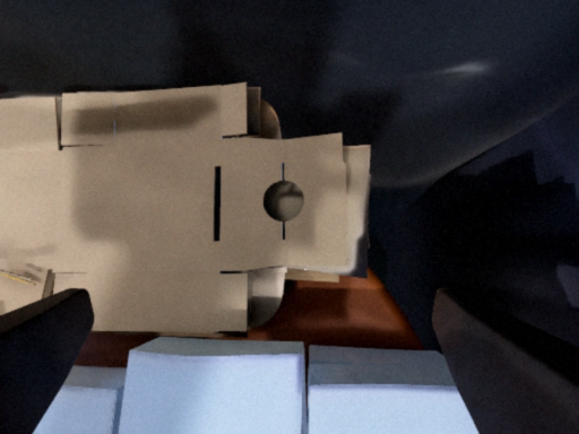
For alignment with point (x=559, y=2), how much vertical motion in the tool frame does the gripper need in meters? Answer in JSON. Use signs: + is down.

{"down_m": -0.098}

Find the gripper-frame vertical offset from the pointing axis to point (x=286, y=423). Give it in meters. Answer in JSON. Use signs: + is down.

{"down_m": 0.073}

Relative to the gripper, is the cardboard blank at (x=158, y=252) on the left? Answer in JSON.

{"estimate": true}

Please estimate how far the cardboard blank at (x=158, y=252) lies ahead of the gripper tips along its pointing axis. Give it in meters. Answer in JSON.

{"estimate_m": 0.092}

Under 0.3 meters from my fingertips to point (x=533, y=277)? Answer in JSON.

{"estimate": false}

How much approach distance remains between the fingertips and point (x=286, y=423) in meters? Answer in JSON.

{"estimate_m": 0.026}

Question for the scene: gripper goes 0.35 meters ahead in its facing direction — is point (x=559, y=2) still beyond it? Answer in JSON.

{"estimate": false}

